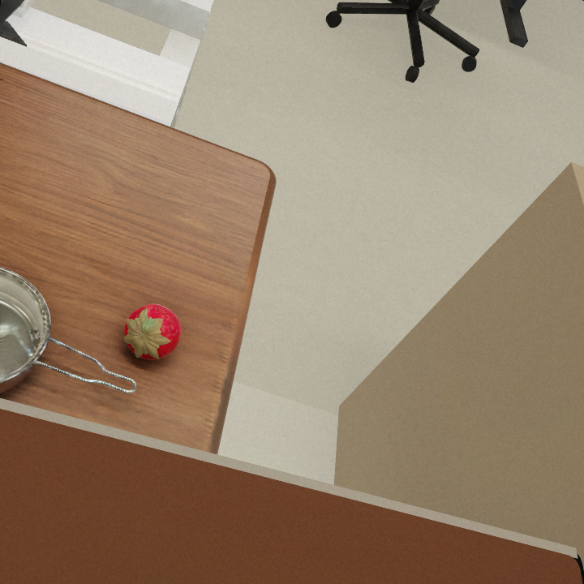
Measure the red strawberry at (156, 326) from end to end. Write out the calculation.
Real size ≈ 4.1 cm
Edge pixels: (132, 351), (172, 311)
Apparent size = √((172 - 132)² + (351 - 311)²) = 57 px
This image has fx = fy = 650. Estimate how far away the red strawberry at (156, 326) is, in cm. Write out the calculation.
Distance = focal length × real size / apparent size = 650 × 4.1 / 57 = 46.8 cm
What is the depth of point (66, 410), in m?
0.433
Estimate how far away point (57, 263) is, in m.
0.502
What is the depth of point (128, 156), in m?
0.600
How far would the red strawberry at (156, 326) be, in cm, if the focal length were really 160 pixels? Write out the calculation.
Distance = focal length × real size / apparent size = 160 × 4.1 / 57 = 11.5 cm
